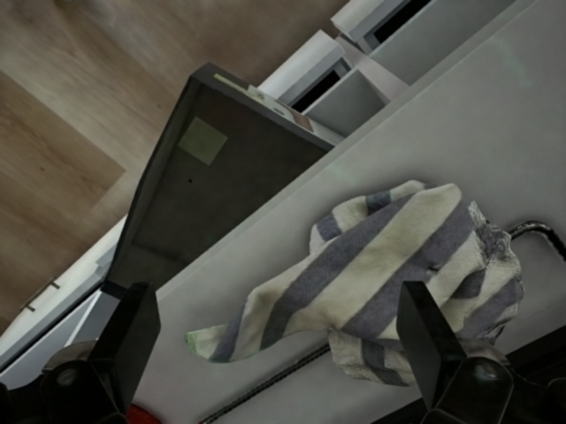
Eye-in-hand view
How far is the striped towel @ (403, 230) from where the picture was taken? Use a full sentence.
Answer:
The camera is separated from the striped towel @ (403, 230) by 28.2 cm.
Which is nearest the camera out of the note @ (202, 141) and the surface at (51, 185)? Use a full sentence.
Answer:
Weighing the note @ (202, 141) against the surface at (51, 185) for camera distance, the nearer is the note @ (202, 141).
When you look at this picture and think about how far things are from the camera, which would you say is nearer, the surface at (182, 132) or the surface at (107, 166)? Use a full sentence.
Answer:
Comparing how far the surface at (182, 132) and the surface at (107, 166) are from the camera, the nearer is the surface at (182, 132).
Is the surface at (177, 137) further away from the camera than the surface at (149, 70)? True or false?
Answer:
False.
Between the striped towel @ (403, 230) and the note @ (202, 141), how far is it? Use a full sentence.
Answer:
The vector from the note @ (202, 141) to the striped towel @ (403, 230) has a length of 32.7 cm.
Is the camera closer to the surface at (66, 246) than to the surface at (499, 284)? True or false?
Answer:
False.
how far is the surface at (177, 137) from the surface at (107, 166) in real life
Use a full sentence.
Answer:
The 3D distance between the surface at (107, 166) and the surface at (177, 137) comes to 54.2 cm.
